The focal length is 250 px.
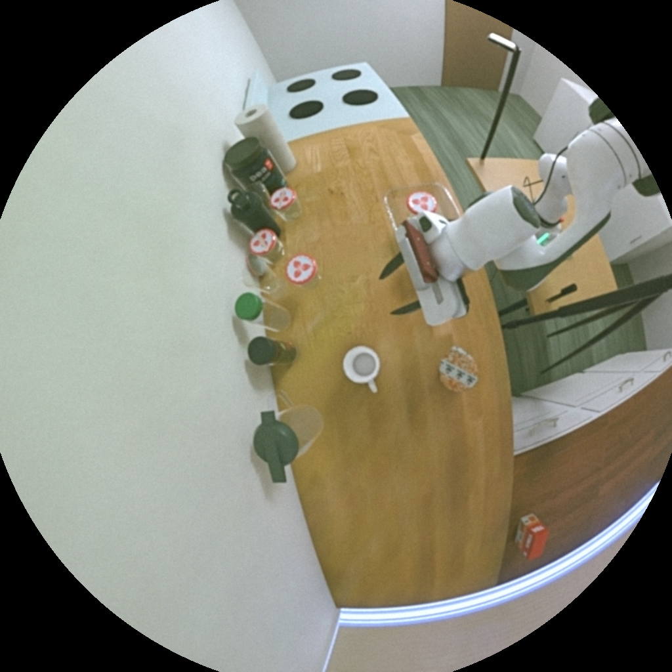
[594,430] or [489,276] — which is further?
[489,276]

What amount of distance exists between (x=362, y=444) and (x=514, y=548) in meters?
0.720

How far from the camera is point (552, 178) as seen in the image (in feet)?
1.232

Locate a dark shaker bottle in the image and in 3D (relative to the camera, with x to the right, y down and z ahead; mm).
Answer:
(258,224), at (-216, -309, 609)

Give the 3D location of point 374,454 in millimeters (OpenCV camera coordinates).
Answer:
(103, 317, 599)

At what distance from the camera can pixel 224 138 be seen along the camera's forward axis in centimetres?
56.7

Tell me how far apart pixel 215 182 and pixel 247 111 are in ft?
0.932

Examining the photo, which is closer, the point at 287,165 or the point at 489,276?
the point at 287,165

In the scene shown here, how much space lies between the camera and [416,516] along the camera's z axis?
1.804 feet

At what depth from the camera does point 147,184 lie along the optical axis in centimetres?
28.6

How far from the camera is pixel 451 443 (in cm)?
56.0

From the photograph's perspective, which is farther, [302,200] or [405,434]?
[302,200]

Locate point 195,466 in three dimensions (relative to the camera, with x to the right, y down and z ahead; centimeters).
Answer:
(-22.7, 21.2, 31.3)

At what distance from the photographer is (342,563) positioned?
56.8 cm

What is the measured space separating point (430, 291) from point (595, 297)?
0.437m

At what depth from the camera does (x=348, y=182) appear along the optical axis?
0.700 meters

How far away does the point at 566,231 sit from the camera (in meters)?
0.249

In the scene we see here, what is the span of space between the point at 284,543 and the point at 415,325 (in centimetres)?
67.2
